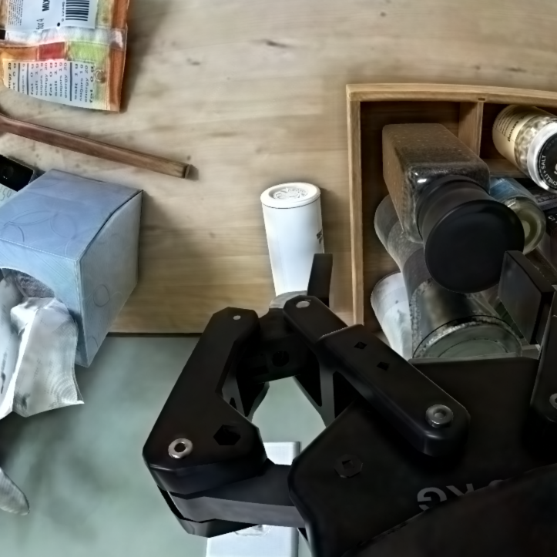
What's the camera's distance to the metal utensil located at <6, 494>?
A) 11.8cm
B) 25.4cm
B)
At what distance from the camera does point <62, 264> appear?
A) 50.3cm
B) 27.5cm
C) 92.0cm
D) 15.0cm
B)
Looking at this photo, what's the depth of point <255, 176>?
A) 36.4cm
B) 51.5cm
A)
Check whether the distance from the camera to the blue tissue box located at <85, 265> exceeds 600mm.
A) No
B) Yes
A)
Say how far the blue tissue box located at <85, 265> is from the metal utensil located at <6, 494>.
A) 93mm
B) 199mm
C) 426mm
B)
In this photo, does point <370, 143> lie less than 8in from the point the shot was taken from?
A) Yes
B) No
B)
